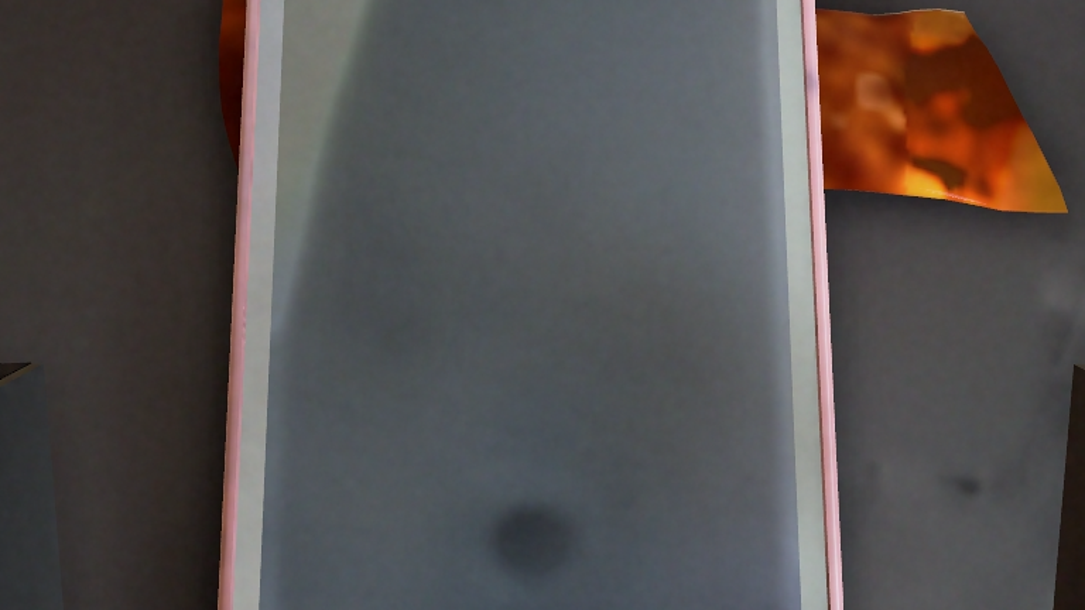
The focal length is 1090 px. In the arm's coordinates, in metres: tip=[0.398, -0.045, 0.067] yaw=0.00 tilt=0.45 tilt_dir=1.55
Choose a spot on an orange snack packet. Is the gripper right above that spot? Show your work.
Orange snack packet: at (894, 86)
Spot straight below the gripper: (554, 456)
Gap right in the picture ≈ 0.044 m
Gap up in the picture ≈ 0.049 m
Picture right, in the arm's axes = (cos(yaw), sin(yaw)) = (cos(0.00), sin(0.00)) = (1.000, 0.000)
Picture up, in the arm's axes = (-sin(yaw), cos(yaw)) = (0.000, 1.000)
Move = gap right × picture right + gap up × picture up = 0.044 × (1.000, 0.000) + 0.049 × (0.000, 1.000) = (0.044, 0.049) m
Target = tip + move = (0.398, -0.045) + (0.044, 0.049) = (0.442, 0.004) m
Length of the move = √(0.044² + 0.049²) = 0.066 m
Lined up (within 0.02 m)? 0.066 ≥ 0.02, so no
